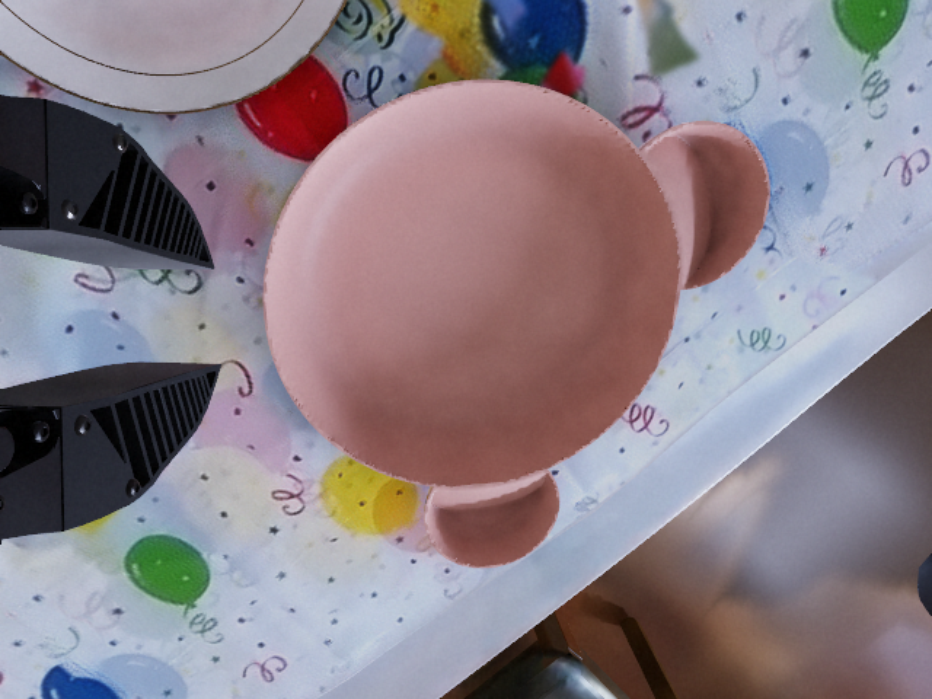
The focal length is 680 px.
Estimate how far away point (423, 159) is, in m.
0.286
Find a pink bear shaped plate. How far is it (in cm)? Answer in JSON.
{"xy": [481, 290], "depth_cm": 31.3}
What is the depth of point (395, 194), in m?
0.289
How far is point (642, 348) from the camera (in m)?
0.315
